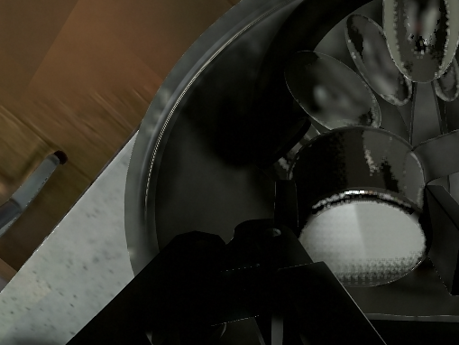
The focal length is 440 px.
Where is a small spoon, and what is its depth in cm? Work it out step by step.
Location: (397, 51)
Edge pixels: (356, 66), (458, 41)
Span in pixels = √((458 - 356)² + (66 - 41)²) = 105 px
Real span ≈ 4.1 cm
Depth = focal length × real span / span in pixels = 440 × 4.1 / 105 = 17.2 cm
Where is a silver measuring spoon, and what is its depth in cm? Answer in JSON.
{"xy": [380, 214], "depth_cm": 13.7}
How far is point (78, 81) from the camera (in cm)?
135.3
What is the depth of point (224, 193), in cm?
17.6
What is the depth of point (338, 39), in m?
0.188
